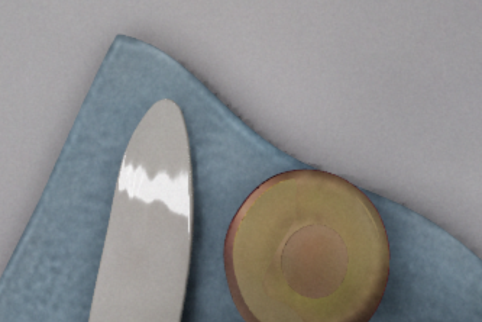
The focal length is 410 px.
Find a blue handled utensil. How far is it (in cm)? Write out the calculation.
Position in the image: (126, 292)
Edges: (100, 261), (187, 277)
Span in the image = sqrt((187 - 100)**2 + (277 - 261)**2) = 88 px
Physical span ~ 2.6 cm
Distance from the camera = focal length * physical span / span in the image = 410 * 2.6 / 88 = 12.1 cm
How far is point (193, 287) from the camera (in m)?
0.13
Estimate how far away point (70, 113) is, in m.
0.14
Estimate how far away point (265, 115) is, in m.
0.14
